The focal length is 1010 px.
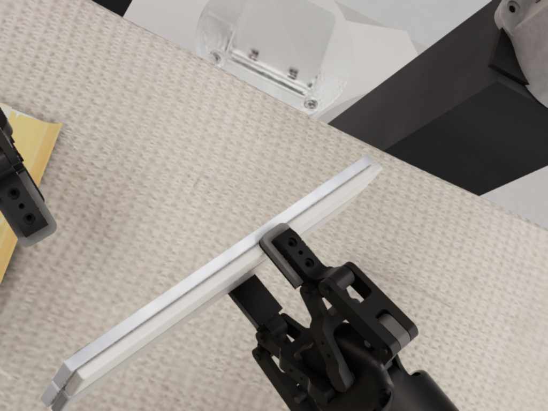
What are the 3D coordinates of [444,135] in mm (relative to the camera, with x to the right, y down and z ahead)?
(200, -82, 1180)

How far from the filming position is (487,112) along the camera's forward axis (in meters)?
1.102

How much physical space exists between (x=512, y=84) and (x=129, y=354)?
0.614 meters

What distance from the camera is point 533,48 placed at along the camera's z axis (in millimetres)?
1026

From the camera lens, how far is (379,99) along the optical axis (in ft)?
4.519

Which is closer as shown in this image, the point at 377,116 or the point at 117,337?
the point at 117,337

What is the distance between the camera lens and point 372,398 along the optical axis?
0.602 metres

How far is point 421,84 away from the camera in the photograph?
1247 mm

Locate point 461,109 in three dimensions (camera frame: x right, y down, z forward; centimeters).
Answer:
(20.7, -10.6, 111.4)

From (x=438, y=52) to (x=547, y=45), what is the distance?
24.2cm

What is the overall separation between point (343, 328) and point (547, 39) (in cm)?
52.0

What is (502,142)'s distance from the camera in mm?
1150

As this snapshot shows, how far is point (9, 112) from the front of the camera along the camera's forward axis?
83.6 cm

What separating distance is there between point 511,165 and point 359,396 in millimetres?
645

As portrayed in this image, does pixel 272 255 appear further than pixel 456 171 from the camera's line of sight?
No

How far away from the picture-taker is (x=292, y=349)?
646mm

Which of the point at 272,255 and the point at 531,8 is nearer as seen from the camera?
the point at 272,255

